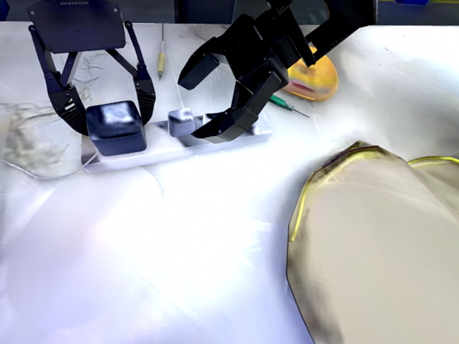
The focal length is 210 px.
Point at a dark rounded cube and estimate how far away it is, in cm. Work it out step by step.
Position in the image: (123, 137)
Opposite edges: (111, 103), (120, 154)
Apparent size = √((120 − 111)² + (154 − 103)²) = 52 px
True size ≈ 7.0 cm
Depth = focal length × true size ÷ apparent size = 210 × 7.0 ÷ 52 = 28.3 cm
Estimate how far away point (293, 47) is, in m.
0.228
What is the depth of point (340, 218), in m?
0.264
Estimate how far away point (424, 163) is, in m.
0.415
